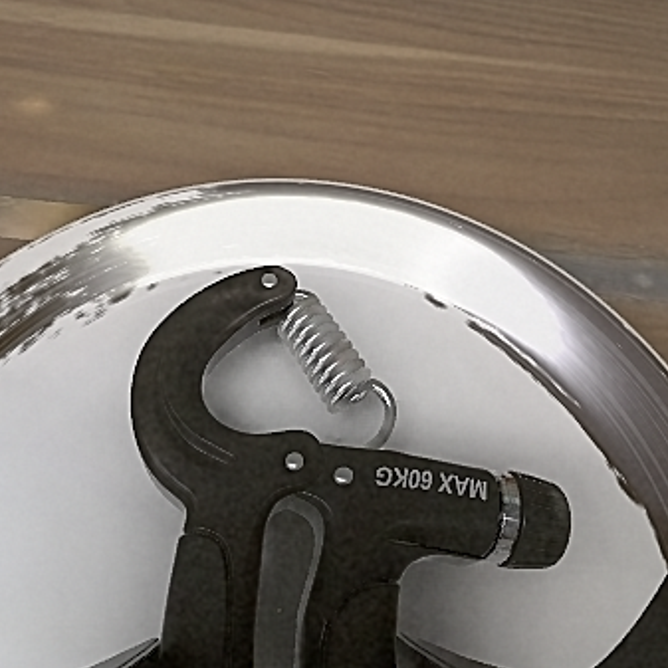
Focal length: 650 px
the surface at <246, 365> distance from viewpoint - 20.0 cm
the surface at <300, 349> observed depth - 16.8 cm
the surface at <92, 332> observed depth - 19.9 cm
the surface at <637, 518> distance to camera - 18.7 cm
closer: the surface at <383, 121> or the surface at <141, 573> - the surface at <141, 573>
